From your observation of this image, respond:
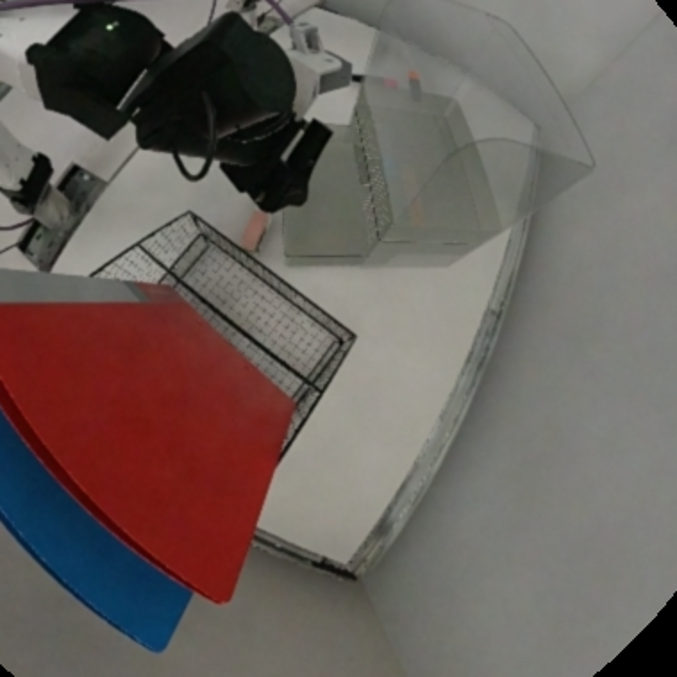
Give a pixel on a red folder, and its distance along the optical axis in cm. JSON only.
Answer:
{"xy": [138, 408], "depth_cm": 16.8}

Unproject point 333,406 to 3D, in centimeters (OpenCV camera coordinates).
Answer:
(-0.7, 10.0, 46.6)

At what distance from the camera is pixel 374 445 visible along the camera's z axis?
0.472 m

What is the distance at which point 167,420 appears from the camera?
0.182m

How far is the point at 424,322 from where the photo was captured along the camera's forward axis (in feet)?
1.656

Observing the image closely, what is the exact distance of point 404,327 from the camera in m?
0.498

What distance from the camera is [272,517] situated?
43.4 cm

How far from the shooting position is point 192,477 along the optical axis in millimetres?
160

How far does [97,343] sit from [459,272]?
1.732ft

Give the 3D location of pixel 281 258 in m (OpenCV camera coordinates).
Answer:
(-0.086, -0.122, 0.471)

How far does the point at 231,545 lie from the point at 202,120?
0.790 ft

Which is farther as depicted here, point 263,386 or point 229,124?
point 263,386

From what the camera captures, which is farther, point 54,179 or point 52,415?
point 54,179

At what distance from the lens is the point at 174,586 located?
138 mm

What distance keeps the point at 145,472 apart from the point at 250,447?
0.111m

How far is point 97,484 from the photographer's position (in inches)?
4.05

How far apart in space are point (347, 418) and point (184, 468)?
0.326 meters

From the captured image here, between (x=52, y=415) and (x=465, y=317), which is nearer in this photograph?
(x=52, y=415)

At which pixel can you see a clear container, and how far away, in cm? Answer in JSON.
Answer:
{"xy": [409, 143], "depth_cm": 27.0}
